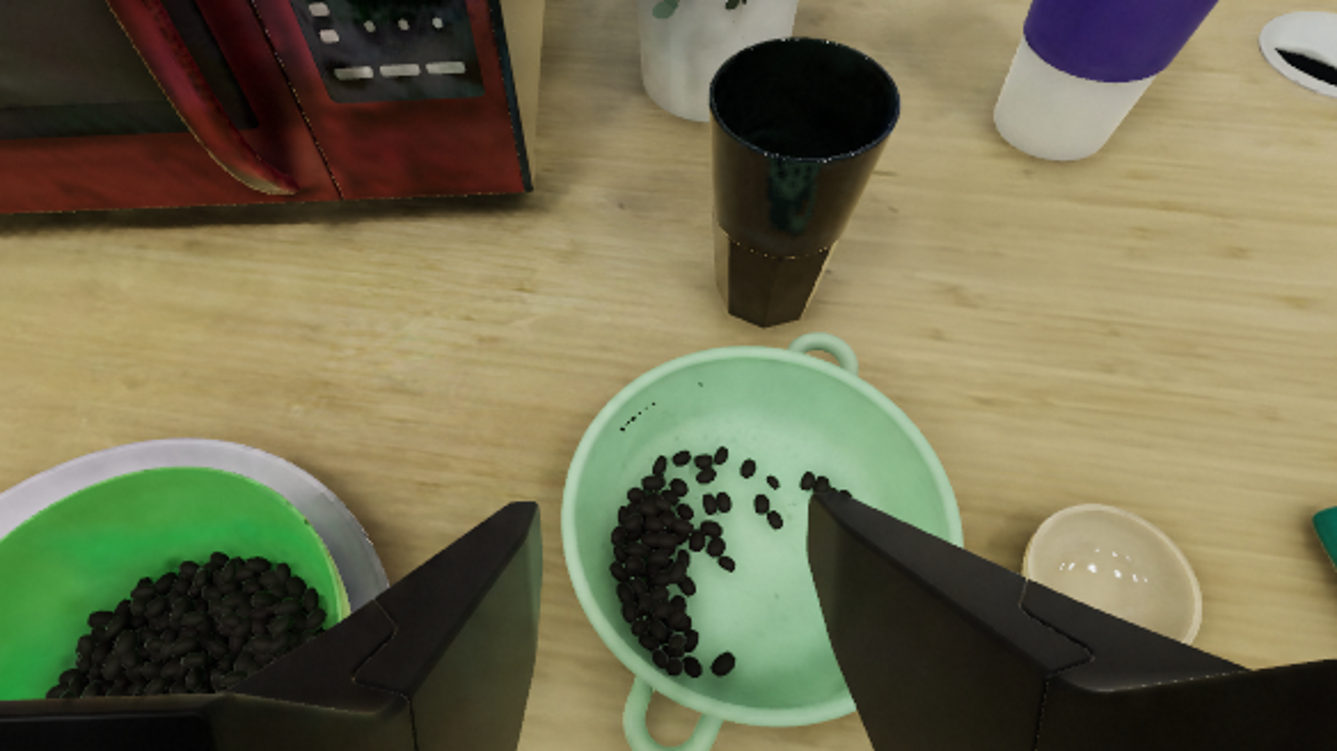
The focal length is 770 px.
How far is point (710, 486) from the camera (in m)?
0.364
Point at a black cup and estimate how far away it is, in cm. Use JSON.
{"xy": [781, 113], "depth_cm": 36.2}
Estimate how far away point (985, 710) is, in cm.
6.5
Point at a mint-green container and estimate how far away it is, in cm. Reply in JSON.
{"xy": [797, 662], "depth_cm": 32.1}
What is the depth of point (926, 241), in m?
0.439
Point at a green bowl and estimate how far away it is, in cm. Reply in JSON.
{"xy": [172, 509], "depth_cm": 32.1}
